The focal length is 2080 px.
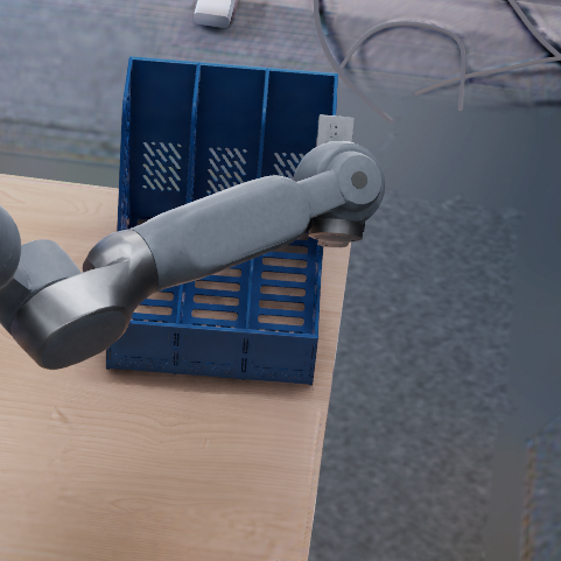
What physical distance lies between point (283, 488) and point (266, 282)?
12.35 inches

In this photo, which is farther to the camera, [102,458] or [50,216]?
[50,216]

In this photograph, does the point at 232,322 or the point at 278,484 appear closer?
the point at 278,484

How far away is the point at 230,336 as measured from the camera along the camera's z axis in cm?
244.9

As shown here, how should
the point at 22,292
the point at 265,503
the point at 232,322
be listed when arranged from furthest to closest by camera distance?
the point at 232,322 > the point at 265,503 > the point at 22,292

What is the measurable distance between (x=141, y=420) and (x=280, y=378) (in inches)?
6.93

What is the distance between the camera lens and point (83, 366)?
2507 millimetres

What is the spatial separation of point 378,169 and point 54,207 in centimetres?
62.8

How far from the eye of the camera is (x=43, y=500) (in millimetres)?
2373

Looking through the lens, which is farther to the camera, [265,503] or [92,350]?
[265,503]

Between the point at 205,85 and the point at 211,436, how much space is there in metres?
0.421

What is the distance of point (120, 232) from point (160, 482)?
0.419m

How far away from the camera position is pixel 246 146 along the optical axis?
2.570 meters

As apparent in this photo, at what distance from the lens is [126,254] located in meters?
2.065

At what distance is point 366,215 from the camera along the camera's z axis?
2202 mm

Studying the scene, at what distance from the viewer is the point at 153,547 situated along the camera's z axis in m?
2.339

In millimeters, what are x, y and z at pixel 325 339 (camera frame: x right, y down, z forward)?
(56, 73, 2560)

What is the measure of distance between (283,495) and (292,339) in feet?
0.604

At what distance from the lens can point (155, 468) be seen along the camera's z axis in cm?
241.3

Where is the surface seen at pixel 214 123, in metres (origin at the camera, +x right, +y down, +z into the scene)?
(-0.081, -0.192, 2.543)

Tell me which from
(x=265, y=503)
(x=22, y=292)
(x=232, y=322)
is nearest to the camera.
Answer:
(x=22, y=292)

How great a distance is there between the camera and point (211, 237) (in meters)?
2.094

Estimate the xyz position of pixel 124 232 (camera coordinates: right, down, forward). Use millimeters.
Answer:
(-157, -48, 2090)
